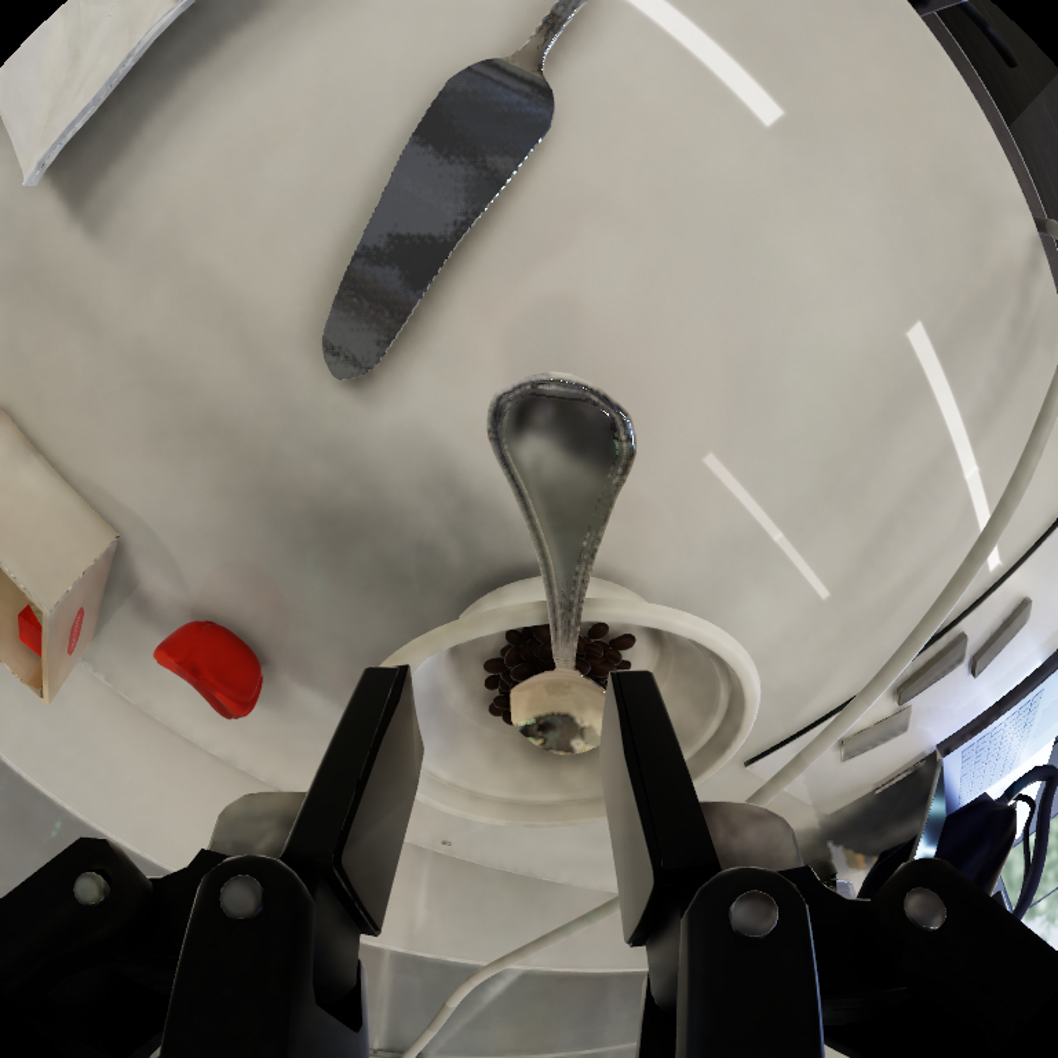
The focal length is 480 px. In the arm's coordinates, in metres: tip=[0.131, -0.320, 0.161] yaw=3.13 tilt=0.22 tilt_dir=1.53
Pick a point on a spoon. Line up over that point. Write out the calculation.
Spoon: at (548, 456)
Spot straight below the gripper: (521, 452)
Error right in the picture ≈ 0.007 m
Error up in the picture ≈ 0.036 m
Picture right, in the arm's axes = (cos(yaw), sin(yaw)) = (cos(3.13), sin(3.13)) = (-1.000, 0.012)
Picture up, in the arm's axes = (-sin(yaw), cos(yaw)) = (-0.012, -1.000)
Move = error right * picture right + error up * picture up = 0.007 * (-1.000, 0.012) + 0.036 * (-0.012, -1.000) = (-0.007, -0.036) m
Target = tip + move = (0.131, -0.320) + (-0.007, -0.036) = (0.124, -0.356) m
Distance to move = sqrt((-0.007)^2 + (-0.036)^2) = 0.037 m
Lined up to begin with (within 0.02 m)? 0.037 >= 0.02, so no
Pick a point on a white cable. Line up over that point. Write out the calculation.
White cable: at (930, 619)
Spot straight below the gripper: (521, 452)
Error right in the picture ≈ 0.160 m
Error up in the picture ≈ -0.038 m
Picture right, in the arm's axes = (cos(yaw), sin(yaw)) = (cos(3.13), sin(3.13)) = (-1.000, 0.012)
Picture up, in the arm's axes = (-sin(yaw), cos(yaw)) = (-0.012, -1.000)
Move = error right * picture right + error up * picture up = 0.160 * (-1.000, 0.012) + (-0.038) * (-0.012, -1.000) = (-0.160, 0.040) m
Target = tip + move = (0.131, -0.320) + (-0.160, 0.040) = (-0.029, -0.280) m
Distance to move = sqrt((-0.160)^2 + 0.040^2) = 0.165 m
Lined up to begin with (within 0.02 m)? 0.165 >= 0.02, so no
